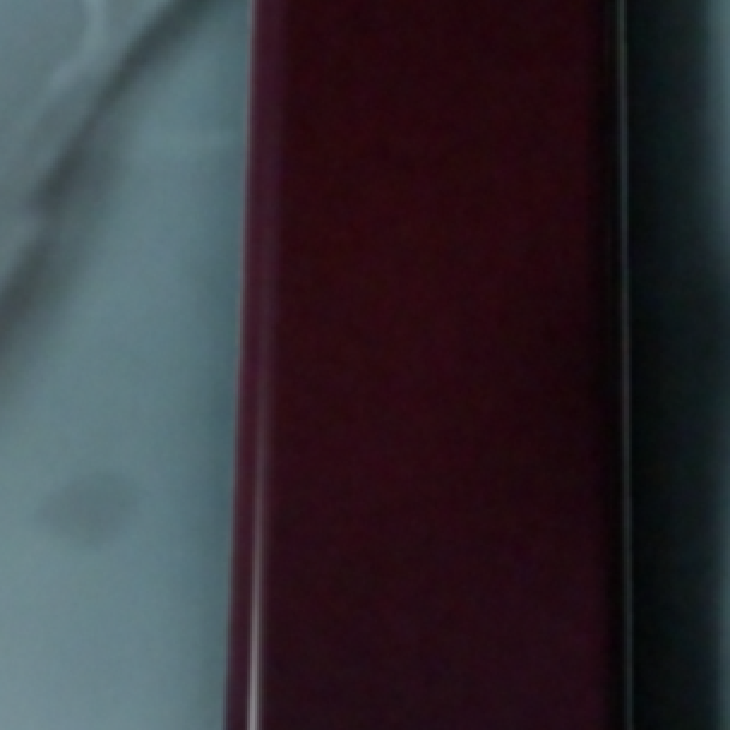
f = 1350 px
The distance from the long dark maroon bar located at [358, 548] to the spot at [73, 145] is 7.0 centimetres.
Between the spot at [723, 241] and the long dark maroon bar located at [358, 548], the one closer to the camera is the long dark maroon bar located at [358, 548].
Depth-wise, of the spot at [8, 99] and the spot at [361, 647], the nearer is the spot at [361, 647].
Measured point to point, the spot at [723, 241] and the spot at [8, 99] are 9.6 centimetres apart.
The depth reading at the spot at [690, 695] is 16.3 centimetres.
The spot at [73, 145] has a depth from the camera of 18.4 centimetres.
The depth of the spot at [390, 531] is 15.1 centimetres.
